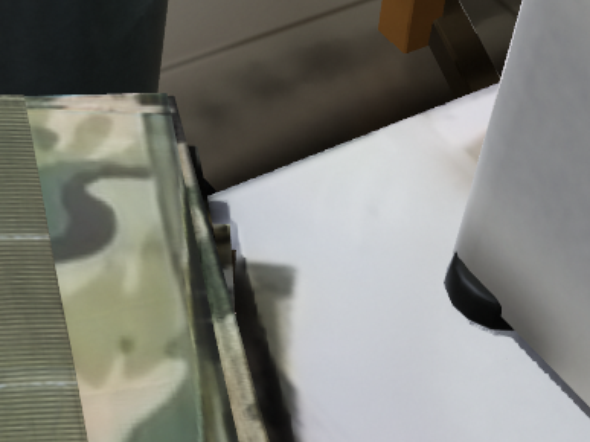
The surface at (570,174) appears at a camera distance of 366 millimeters.
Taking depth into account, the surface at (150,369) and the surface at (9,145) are 68 millimeters apart.
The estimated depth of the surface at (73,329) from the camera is 353 millimeters.
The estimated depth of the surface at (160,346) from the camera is 353 millimeters.
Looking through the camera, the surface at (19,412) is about 333 millimeters away.
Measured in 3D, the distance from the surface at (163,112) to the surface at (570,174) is 95 millimeters.
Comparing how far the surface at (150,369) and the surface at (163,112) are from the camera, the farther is the surface at (163,112).
